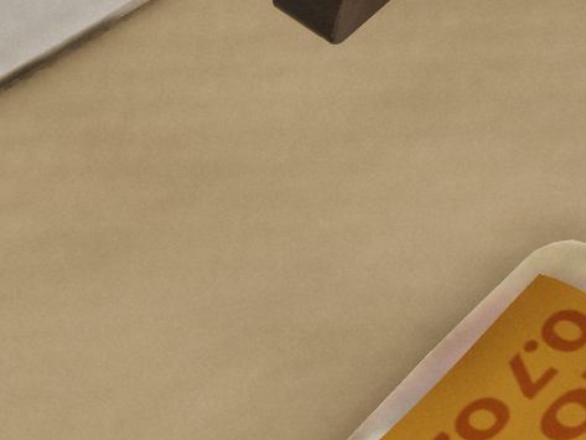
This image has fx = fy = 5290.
Straight-line distance, point column 4, row 92 to point column 46, row 109? I need it in m.
~0.005 m
At what distance from the camera does point column 46, row 109 appear? I need it in m.
Close to 0.514 m.
Quick sanity check: point column 162, row 162 more than 0.4 m out from the camera? Return a boolean.
True
Give the 3D distance separating point column 471, row 207 and point column 162, row 162. I need it in m.
Approximately 0.030 m.
What's the z-distance of point column 425, row 25 from the camera? I need it in m.
Depth: 0.528 m.
Distance of point column 471, row 207 from the lens? I need it in m.
It's about 0.513 m away.
